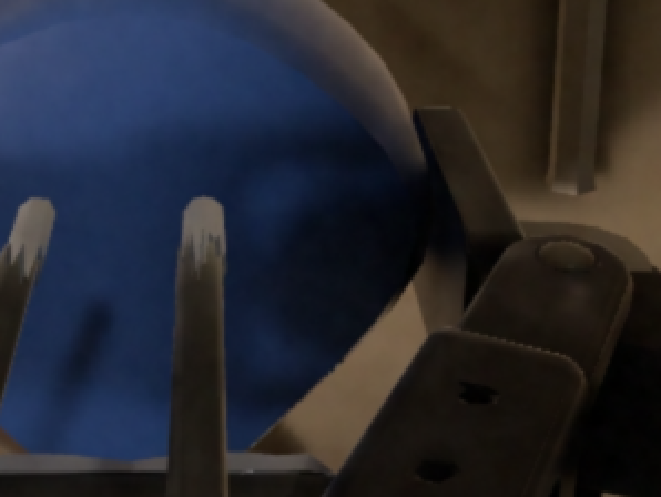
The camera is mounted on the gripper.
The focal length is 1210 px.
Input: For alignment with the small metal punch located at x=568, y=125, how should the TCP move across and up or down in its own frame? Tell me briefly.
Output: Go 78 mm to the right and 25 mm down.
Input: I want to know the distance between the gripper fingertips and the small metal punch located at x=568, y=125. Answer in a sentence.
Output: The distance separating the small metal punch from the fingertips is 110 mm.
